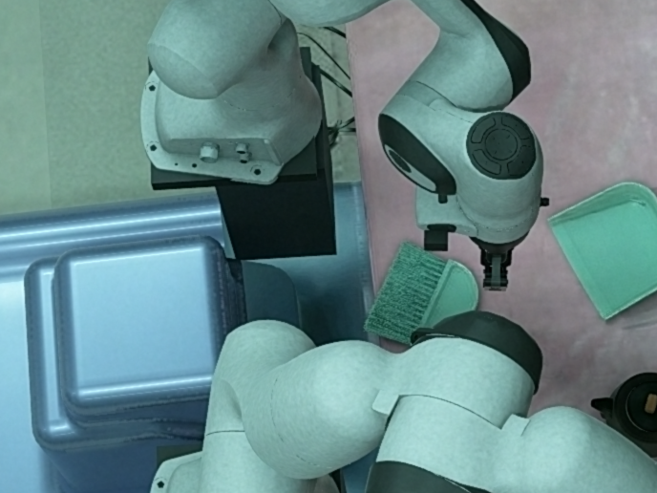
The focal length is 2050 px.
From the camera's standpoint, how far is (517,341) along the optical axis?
1792 mm

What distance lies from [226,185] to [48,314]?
272 millimetres

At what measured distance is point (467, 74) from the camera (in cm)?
207.2

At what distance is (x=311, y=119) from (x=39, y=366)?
450 mm

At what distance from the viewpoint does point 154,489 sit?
2393 millimetres

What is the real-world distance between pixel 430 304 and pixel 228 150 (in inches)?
12.12

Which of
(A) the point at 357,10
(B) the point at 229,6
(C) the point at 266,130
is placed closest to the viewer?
(A) the point at 357,10

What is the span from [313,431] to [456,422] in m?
0.144

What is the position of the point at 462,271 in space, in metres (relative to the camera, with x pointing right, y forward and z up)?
(0.162, 2.480, -0.031)

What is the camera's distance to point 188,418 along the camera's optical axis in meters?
2.515

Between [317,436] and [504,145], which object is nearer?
[317,436]

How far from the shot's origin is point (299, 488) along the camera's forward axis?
6.657 feet

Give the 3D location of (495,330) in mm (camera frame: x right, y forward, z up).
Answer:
(146, 1791, -73)

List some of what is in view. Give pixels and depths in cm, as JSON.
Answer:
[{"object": "green dustpan", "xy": [609, 257], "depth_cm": 248.2}, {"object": "black container", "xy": [618, 415], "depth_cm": 236.5}, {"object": "green brush", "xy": [435, 298], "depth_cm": 246.7}]

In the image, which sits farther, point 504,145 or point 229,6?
point 229,6

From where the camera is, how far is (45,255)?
113.75 inches

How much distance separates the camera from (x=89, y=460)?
2575 mm

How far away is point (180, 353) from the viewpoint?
8.008 feet
